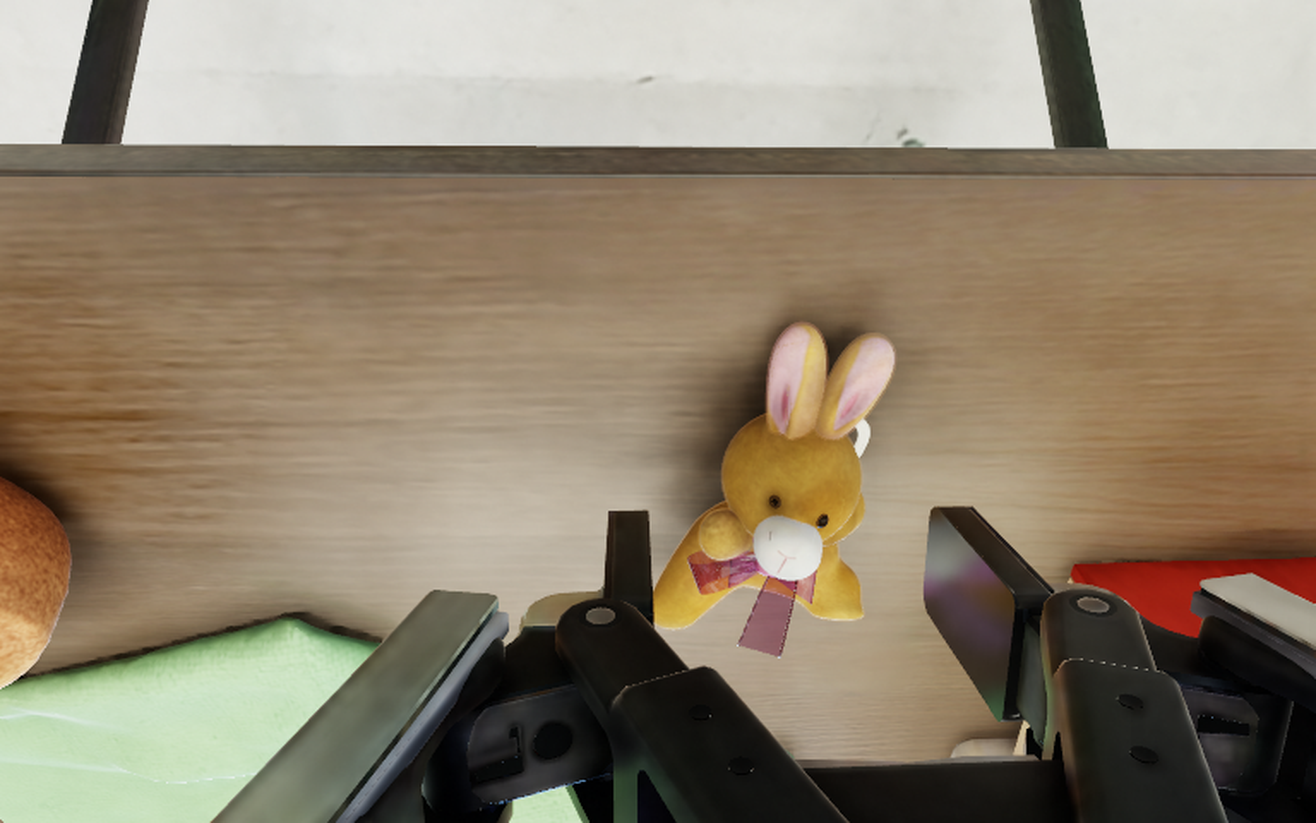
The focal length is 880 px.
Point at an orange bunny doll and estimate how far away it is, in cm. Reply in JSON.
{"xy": [794, 544], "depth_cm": 20.2}
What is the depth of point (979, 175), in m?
0.187
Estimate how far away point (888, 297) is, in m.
0.205
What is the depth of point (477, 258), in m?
0.196
